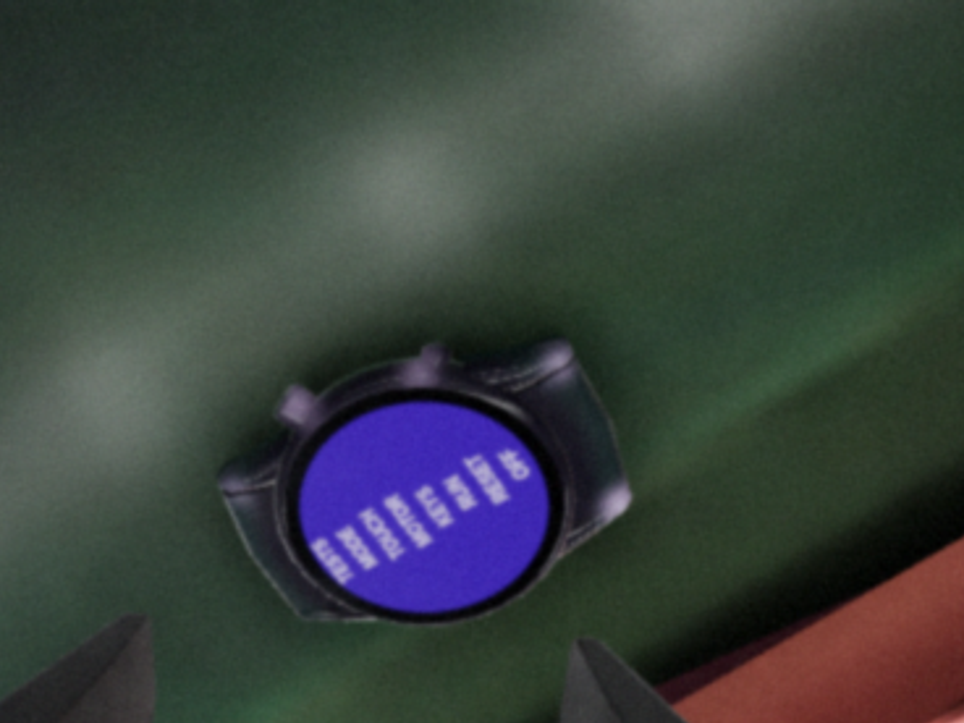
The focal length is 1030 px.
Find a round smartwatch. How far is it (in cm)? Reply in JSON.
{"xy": [391, 454], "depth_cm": 13.8}
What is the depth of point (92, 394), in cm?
14.8
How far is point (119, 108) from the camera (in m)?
0.131
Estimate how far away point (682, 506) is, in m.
0.154
